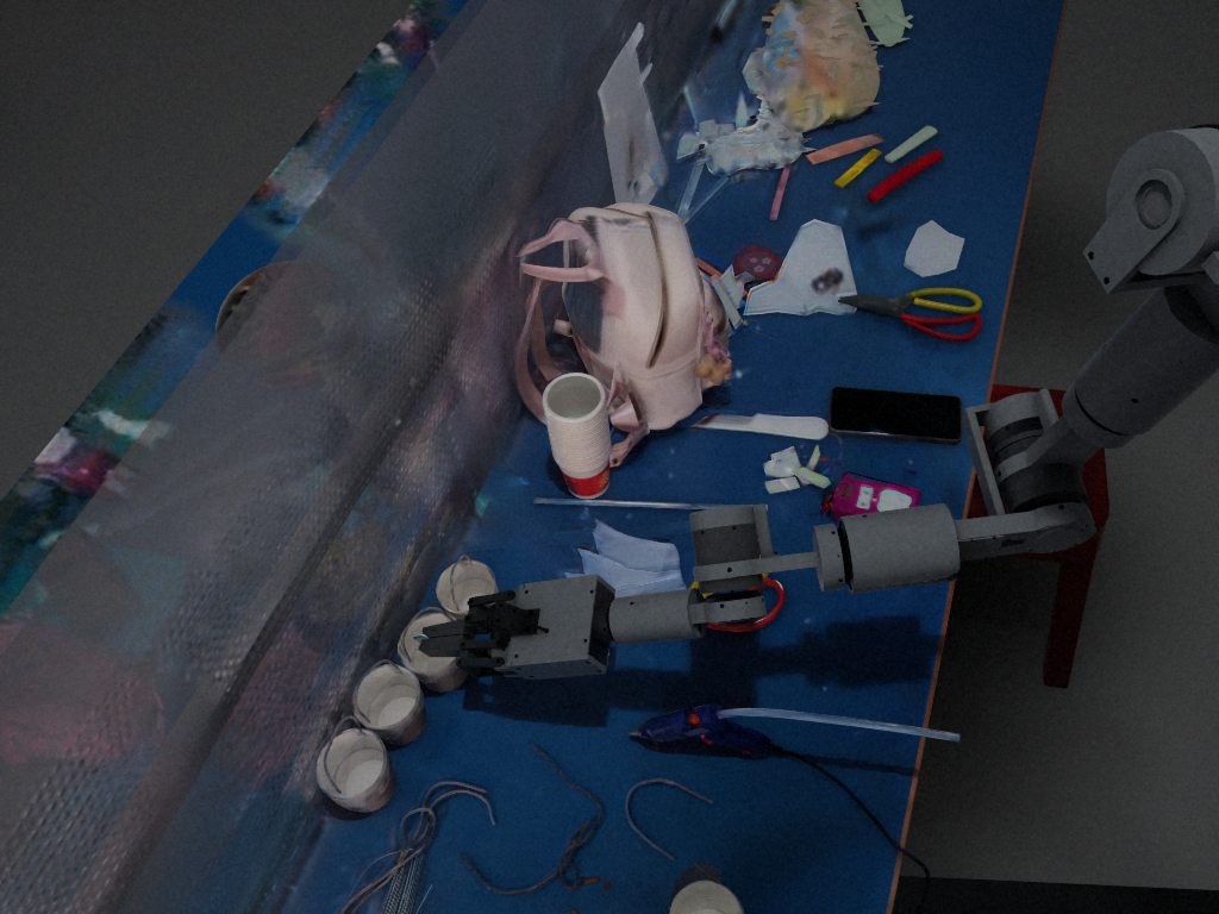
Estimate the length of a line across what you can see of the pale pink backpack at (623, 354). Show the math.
True size ≈ 29.9 cm
Edge pixels: (557, 218), (659, 429)
Apparent size = √((659 - 557)² + (429 - 218)²) = 234 px
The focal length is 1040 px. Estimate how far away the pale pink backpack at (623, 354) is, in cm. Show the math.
Distance from the camera = focal length · true size / apparent size = 1040 · 29.9 / 234 = 132.9 cm
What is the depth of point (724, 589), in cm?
93.3
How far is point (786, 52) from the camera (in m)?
1.805
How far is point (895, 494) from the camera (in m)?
1.239
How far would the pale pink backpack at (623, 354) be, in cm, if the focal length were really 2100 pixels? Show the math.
Distance from the camera = focal length · true size / apparent size = 2100 · 29.9 / 234 = 268.3 cm
